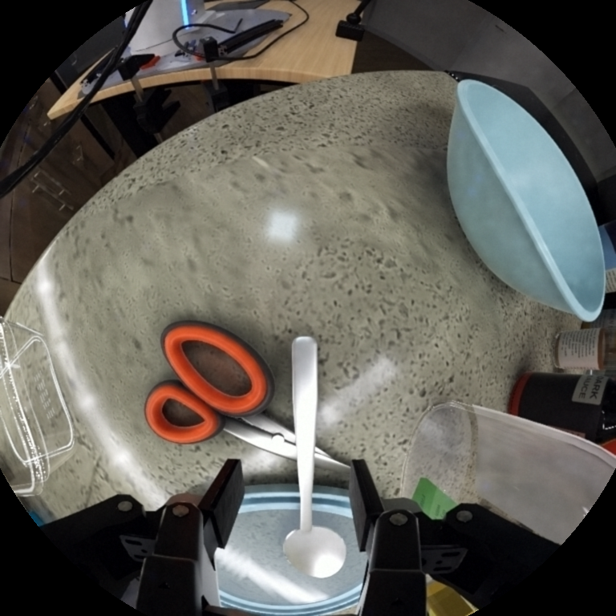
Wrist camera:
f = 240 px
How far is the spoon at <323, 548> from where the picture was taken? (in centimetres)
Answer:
Approx. 10.5 centimetres.
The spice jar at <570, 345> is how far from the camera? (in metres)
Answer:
Approx. 0.128 metres.
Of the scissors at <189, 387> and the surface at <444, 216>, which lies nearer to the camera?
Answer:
The scissors at <189, 387>.
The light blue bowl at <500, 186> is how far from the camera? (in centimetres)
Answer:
Approx. 7.4 centimetres.
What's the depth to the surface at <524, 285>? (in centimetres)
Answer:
Approx. 10.0 centimetres.
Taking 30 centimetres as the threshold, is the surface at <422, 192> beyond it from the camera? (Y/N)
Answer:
N.
